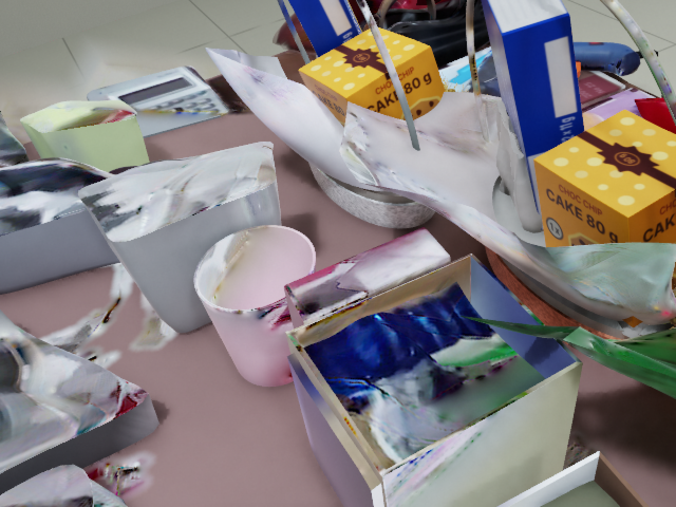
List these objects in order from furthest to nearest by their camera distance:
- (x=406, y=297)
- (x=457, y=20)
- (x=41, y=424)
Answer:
1. (x=457, y=20)
2. (x=41, y=424)
3. (x=406, y=297)

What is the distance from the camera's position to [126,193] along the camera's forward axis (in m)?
0.534

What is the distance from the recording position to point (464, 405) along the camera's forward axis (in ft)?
1.223

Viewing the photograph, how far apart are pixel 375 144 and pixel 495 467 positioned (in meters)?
0.258

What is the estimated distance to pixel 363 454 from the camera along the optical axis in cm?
34.6

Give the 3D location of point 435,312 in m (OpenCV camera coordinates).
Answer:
(0.059, 0.036, 0.419)

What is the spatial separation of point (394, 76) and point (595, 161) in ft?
0.530

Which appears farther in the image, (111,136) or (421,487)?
(111,136)

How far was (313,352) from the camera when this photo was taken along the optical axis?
40.9cm

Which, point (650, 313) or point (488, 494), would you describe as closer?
point (488, 494)

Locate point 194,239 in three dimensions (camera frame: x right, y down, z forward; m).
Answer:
(-0.109, -0.011, 0.527)

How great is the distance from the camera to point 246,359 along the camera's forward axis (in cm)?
51.2

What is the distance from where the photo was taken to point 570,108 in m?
0.474

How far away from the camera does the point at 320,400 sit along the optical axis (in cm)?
38.4

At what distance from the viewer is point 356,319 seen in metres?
0.428

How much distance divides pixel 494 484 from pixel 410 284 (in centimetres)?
12.6

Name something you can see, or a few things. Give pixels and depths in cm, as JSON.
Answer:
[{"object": "pink box", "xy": [407, 257], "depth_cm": 44.3}]

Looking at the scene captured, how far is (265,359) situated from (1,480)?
19.4 centimetres
